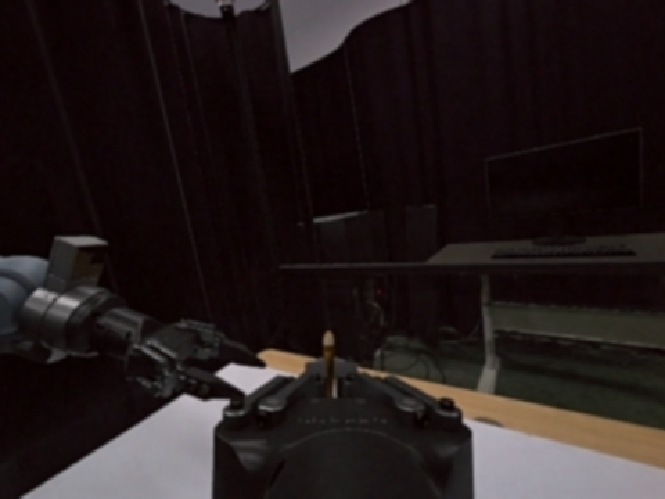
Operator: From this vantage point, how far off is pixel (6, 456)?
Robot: 100.2 cm
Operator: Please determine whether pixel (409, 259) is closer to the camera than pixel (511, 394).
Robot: no
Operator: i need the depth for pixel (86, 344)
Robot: 29.2 cm
